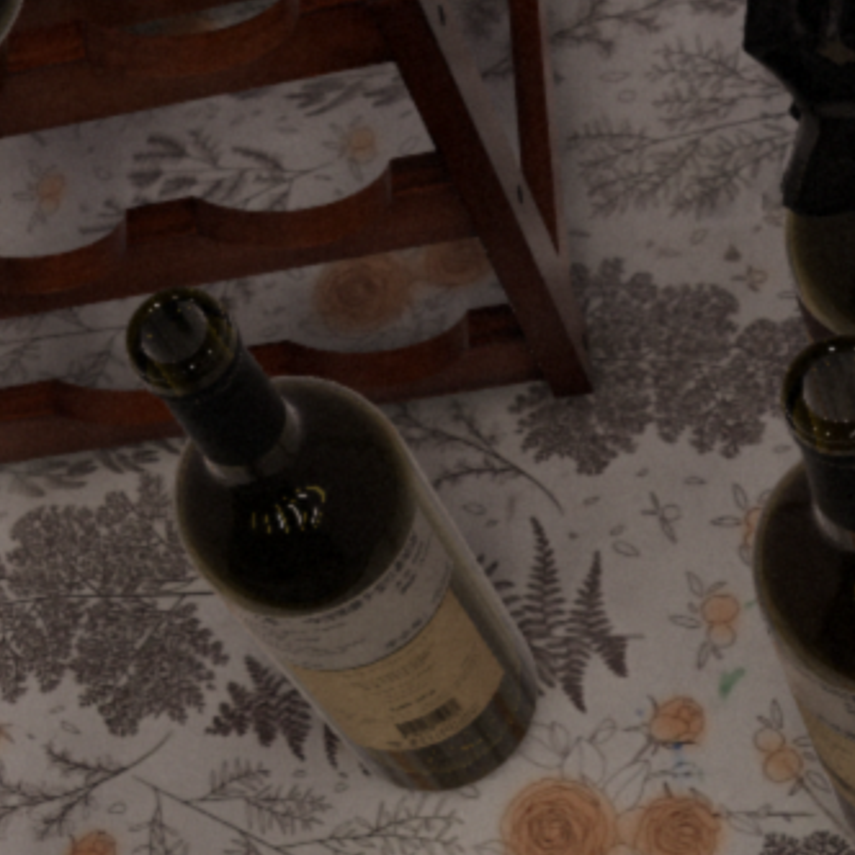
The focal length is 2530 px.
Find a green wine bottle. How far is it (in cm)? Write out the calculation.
Location: (274, 472)
Edge pixels: (221, 601), (420, 468)
Size in pixels = √((420 − 221)² + (601 − 468)²) = 239 px
Actual size ≈ 7.2 cm
Distance from the camera = focal length × actual size / size in pixels = 2530 × 7.2 / 239 = 76.2 cm
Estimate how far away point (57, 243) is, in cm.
108.6
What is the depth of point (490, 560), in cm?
94.1
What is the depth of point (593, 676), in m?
0.905
